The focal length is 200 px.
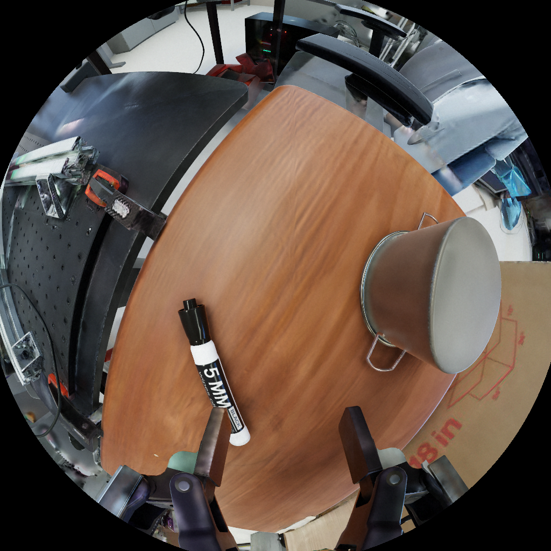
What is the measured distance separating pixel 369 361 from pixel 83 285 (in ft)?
0.862

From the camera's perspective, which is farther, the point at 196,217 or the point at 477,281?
the point at 196,217

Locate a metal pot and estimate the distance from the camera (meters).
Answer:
(403, 285), 0.089 meters

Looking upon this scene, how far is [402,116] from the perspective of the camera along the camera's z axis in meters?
0.224

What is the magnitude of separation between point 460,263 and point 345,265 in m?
0.079

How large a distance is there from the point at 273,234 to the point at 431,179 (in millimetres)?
172

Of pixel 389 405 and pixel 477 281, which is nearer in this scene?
pixel 477 281

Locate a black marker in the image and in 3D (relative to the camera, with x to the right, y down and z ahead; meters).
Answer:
(219, 390), at (-0.037, 0.077, 0.113)

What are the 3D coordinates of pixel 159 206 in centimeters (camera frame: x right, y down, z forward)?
(-10.5, -6.2, 15.0)

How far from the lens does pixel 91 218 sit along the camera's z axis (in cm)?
12.5

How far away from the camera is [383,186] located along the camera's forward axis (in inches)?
5.35

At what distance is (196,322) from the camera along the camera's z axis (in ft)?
0.365

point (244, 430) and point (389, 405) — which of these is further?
point (389, 405)

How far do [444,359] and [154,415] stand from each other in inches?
8.67

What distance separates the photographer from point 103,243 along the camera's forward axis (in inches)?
5.45

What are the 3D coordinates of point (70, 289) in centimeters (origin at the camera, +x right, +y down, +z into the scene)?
(-20.6, 1.4, 12.4)

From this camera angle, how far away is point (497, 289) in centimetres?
7.2

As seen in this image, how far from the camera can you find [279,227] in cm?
13.1

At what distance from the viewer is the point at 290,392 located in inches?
5.24
